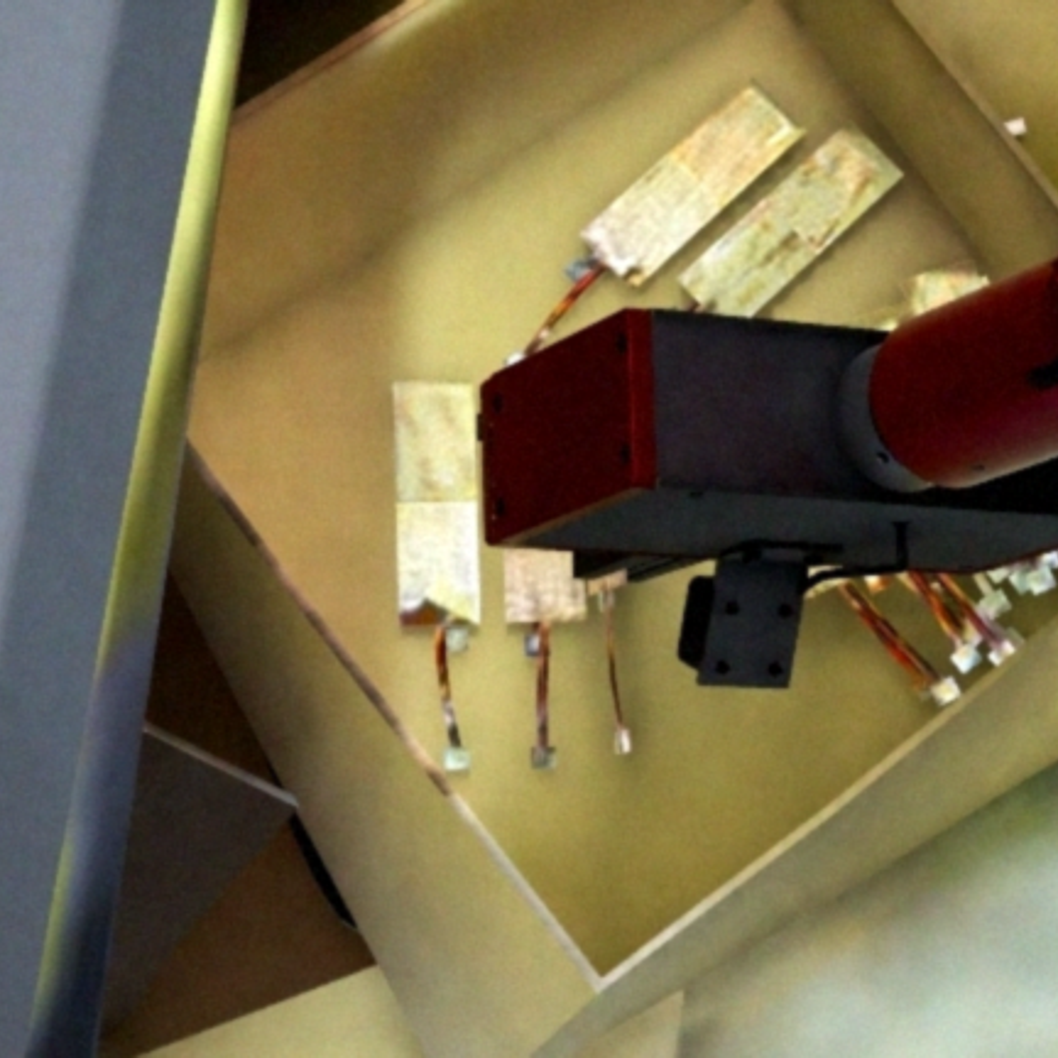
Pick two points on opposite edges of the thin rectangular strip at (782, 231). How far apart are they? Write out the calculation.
True span ≈ 2.3 cm
Edge pixels: (757, 204), (810, 261)
Span in pixels = √((810 - 757)² + (261 - 204)²) = 78 px
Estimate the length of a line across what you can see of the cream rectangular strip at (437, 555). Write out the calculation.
True span ≈ 9.5 cm
Edge pixels: (433, 379), (441, 704)
Span in pixels = √((441 - 433)² + (704 - 379)²) = 325 px
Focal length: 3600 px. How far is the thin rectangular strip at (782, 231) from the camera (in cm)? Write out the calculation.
Distance = focal length × true span / span in pixels = 3600 × 2.3 / 78 = 106.2 cm
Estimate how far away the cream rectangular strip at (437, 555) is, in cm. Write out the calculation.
Distance = focal length × true span / span in pixels = 3600 × 9.5 / 325 = 105.2 cm
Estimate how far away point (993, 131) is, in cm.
101.0
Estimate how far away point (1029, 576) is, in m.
1.028
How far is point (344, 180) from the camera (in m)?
1.019
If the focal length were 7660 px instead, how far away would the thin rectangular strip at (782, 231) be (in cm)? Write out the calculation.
Distance = focal length × true span / span in pixels = 7660 × 2.3 / 78 = 225.9 cm
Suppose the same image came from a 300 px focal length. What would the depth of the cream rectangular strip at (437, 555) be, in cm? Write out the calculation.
Distance = focal length × true span / span in pixels = 300 × 9.5 / 325 = 8.8 cm
